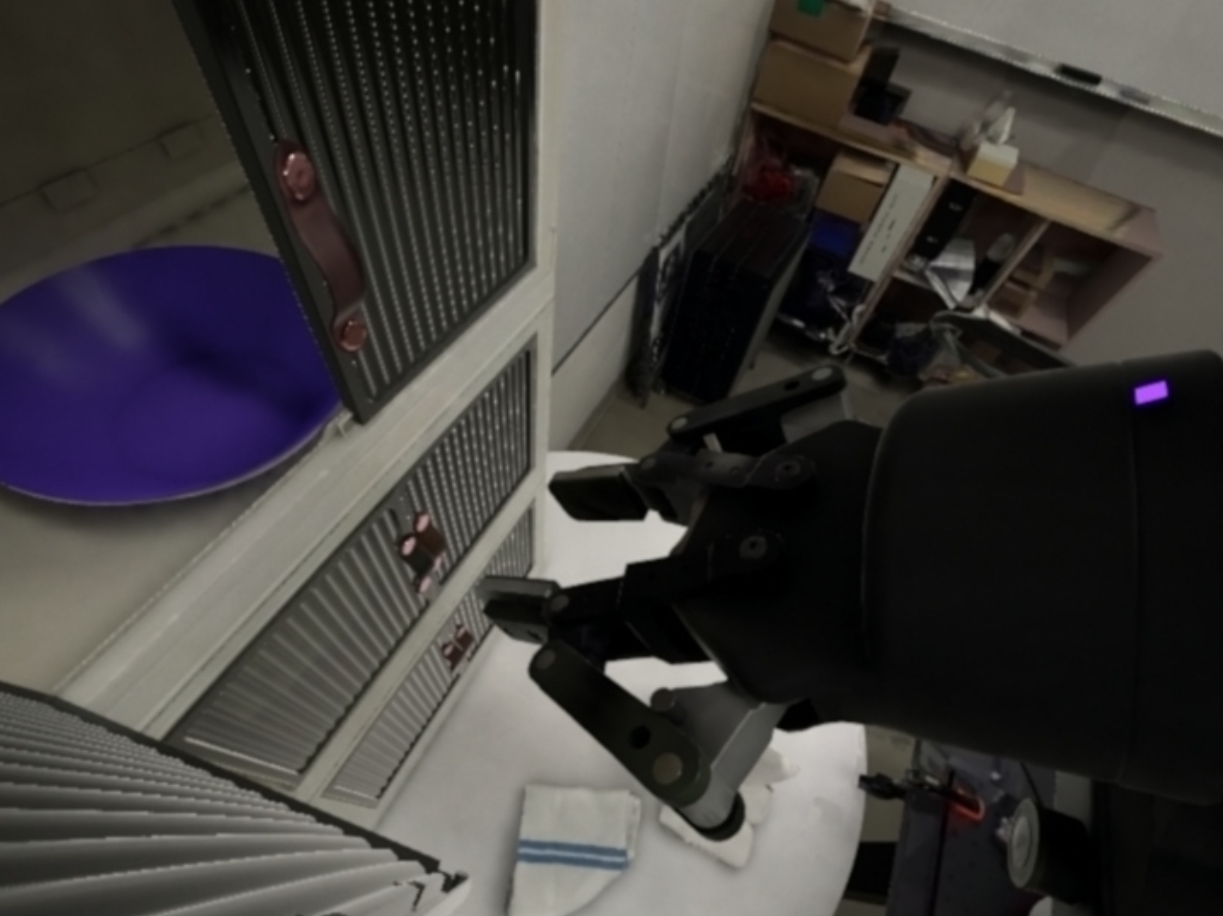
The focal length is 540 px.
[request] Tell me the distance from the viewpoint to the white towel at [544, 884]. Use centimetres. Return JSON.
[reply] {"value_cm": 66.5}
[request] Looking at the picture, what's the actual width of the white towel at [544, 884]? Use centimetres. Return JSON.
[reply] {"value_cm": 14.8}
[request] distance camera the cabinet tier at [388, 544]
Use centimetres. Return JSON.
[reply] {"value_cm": 41.4}
